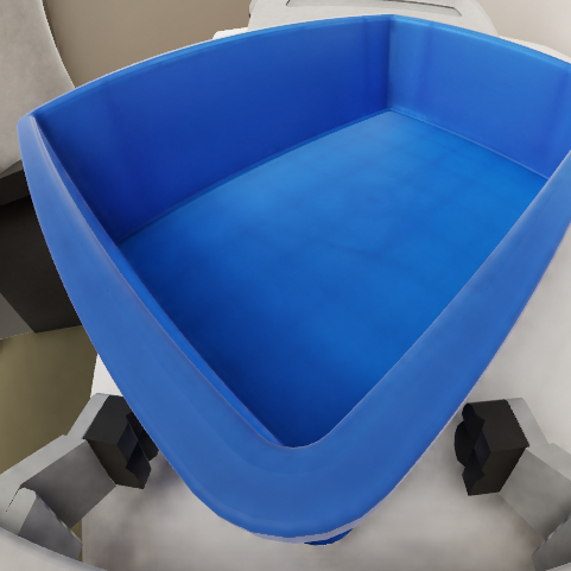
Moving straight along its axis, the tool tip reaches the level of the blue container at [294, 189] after 11.3 cm.
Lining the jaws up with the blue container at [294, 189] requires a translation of 0.9 cm left and 3.2 cm up.
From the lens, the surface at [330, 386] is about 10.5 cm away.
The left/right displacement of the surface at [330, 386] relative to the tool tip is 0.7 cm right.
